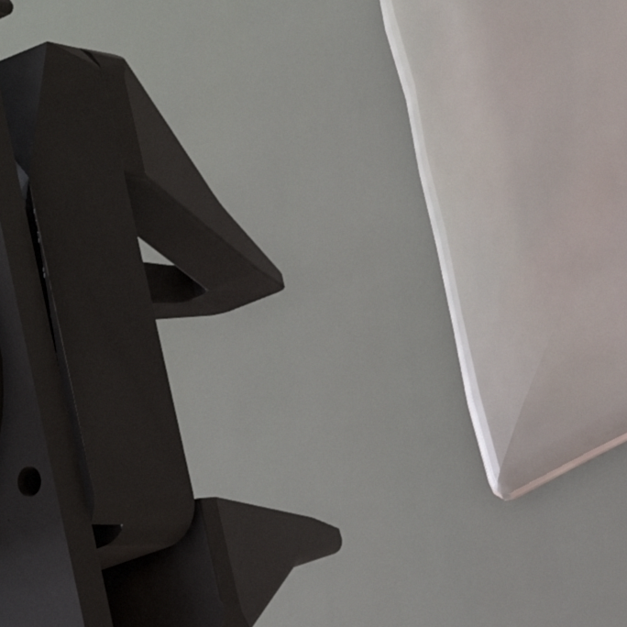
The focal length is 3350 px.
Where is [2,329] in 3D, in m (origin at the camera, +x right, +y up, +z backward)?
(-0.041, -0.002, -0.436)

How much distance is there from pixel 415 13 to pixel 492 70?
2.3 centimetres

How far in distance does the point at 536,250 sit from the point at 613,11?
42 mm

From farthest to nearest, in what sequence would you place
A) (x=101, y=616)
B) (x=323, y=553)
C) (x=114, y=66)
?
(x=323, y=553) → (x=114, y=66) → (x=101, y=616)

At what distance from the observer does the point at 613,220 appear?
54.0 centimetres

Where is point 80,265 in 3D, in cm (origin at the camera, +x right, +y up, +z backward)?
(-3.2, 0.6, -45.2)

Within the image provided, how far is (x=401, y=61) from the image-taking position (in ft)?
1.908

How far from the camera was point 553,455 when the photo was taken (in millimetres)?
538

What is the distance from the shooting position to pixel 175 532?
0.449m

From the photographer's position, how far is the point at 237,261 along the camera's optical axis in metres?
0.512

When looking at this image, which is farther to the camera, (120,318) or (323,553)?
(323,553)

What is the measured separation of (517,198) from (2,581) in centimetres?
15.1

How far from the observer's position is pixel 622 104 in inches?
21.44

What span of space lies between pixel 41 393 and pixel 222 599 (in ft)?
0.129

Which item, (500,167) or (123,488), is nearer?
(123,488)

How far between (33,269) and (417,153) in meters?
0.147

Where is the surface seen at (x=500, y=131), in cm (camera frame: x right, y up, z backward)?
(3.1, 3.0, -56.0)

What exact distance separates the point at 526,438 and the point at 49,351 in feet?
0.412

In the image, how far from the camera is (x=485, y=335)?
21.73 inches

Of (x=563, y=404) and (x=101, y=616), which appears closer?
(x=101, y=616)

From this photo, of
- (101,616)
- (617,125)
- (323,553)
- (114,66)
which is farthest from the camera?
(617,125)

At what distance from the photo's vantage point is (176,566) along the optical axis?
1.487ft

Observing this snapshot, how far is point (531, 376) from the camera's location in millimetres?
543
